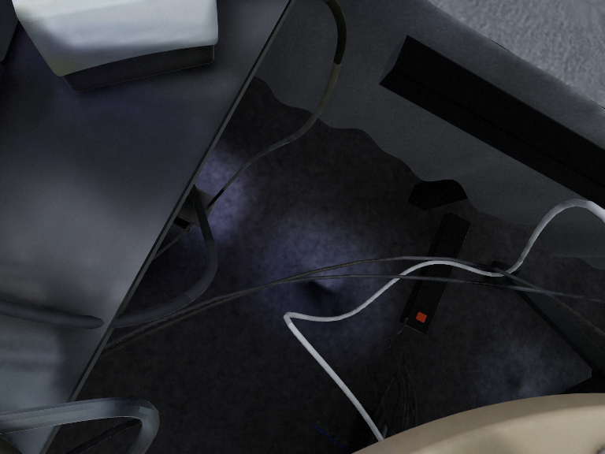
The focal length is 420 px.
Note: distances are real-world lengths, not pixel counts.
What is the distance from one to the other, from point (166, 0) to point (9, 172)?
10.8cm

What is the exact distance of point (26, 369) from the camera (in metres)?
0.19

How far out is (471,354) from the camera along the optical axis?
3.350ft

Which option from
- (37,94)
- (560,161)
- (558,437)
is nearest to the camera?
(37,94)

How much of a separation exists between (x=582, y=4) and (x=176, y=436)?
3.060 ft

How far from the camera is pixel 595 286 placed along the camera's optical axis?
1116 mm

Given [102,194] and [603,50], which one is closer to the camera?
[102,194]

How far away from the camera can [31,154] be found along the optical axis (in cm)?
19.7

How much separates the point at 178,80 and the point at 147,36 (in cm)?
4.0

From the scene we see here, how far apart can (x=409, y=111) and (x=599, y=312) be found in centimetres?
103.8

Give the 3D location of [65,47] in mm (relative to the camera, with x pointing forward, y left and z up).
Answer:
(166, 93, 70)

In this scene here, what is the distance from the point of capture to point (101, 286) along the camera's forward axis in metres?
0.20

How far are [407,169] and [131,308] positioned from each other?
0.70m

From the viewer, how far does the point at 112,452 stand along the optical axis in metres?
0.84

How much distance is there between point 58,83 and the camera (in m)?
0.20

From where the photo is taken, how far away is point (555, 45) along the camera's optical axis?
0.27m

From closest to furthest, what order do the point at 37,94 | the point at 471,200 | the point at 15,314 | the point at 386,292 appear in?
the point at 15,314
the point at 37,94
the point at 471,200
the point at 386,292

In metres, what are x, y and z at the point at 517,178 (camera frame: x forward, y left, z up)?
(0.425, -0.217, 0.049)

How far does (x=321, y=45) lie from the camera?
1.142ft

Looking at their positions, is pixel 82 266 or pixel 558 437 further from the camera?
pixel 558 437

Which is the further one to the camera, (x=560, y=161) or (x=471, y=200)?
(x=471, y=200)

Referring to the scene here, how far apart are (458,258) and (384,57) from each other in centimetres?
80.9

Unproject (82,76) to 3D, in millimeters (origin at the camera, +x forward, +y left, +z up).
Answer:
(189, 99, 68)
